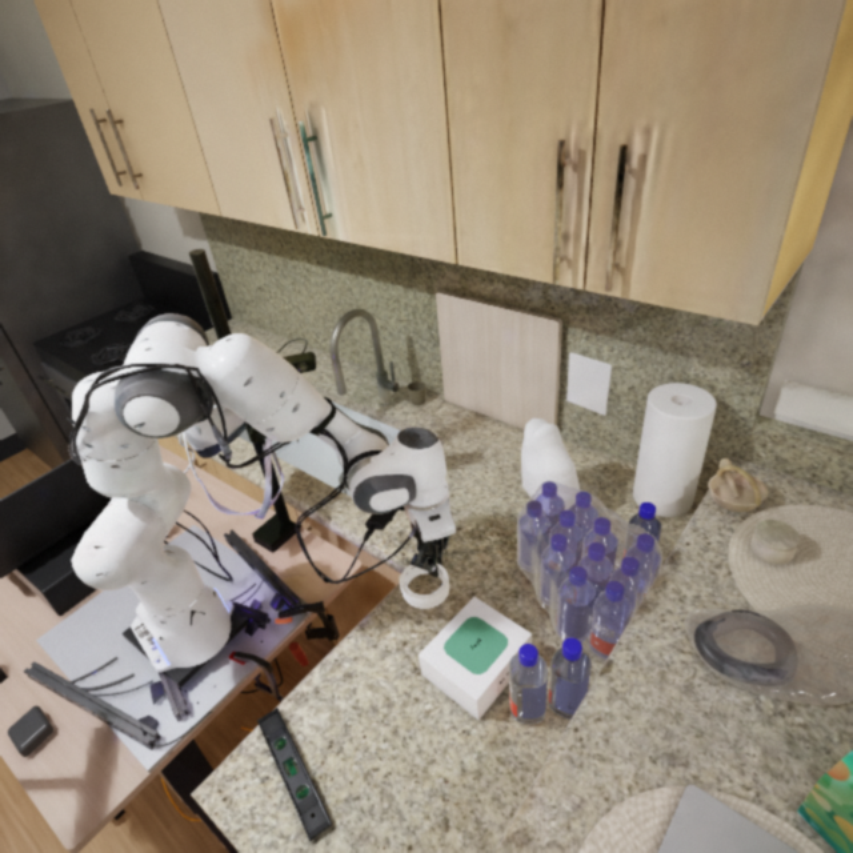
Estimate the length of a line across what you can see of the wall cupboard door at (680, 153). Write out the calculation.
True span ≈ 27.5 cm
Opposite edges: (596, 148), (803, 162)
Span in pixels = sqrt((803 - 596)^2 + (162 - 148)^2) = 207 px
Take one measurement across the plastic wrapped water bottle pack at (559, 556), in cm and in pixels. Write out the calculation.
True span ≈ 27.7 cm
Opposite edges: (517, 530), (638, 605)
Span in pixels = sqrt((638 - 517)^2 + (605 - 530)^2) = 142 px
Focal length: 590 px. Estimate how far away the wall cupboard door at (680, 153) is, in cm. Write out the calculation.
Distance from the camera = focal length * true span / span in pixels = 590 * 27.5 / 207 = 78.4 cm
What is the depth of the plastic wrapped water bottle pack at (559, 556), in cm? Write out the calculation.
Distance from the camera = focal length * true span / span in pixels = 590 * 27.7 / 142 = 115.1 cm
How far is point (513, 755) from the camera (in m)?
0.973
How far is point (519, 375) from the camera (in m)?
1.583
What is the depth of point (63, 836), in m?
0.974
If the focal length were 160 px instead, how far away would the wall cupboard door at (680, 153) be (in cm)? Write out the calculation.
Distance from the camera = focal length * true span / span in pixels = 160 * 27.5 / 207 = 21.3 cm
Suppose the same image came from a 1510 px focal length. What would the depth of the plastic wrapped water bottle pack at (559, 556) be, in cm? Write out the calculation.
Distance from the camera = focal length * true span / span in pixels = 1510 * 27.7 / 142 = 294.6 cm
